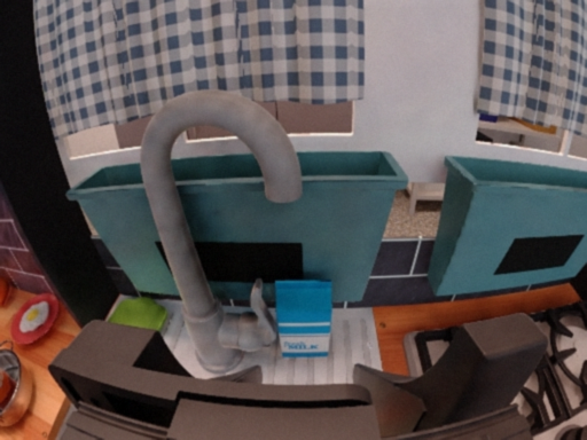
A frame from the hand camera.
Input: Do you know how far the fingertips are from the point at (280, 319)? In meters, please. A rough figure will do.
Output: 0.07
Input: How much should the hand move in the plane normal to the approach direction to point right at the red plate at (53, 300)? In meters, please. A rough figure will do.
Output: left: 0.35, down: 0.08
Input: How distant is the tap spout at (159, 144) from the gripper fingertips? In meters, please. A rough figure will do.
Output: 0.15
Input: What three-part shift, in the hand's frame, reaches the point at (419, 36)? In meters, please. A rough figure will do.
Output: right: 0.08, up: 0.20, forward: 0.08
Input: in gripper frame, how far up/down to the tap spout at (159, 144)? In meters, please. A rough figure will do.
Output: up: 0.12
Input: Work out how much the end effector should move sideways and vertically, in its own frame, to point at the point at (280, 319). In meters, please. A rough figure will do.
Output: left: 0.02, down: 0.02
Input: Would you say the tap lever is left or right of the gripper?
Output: left
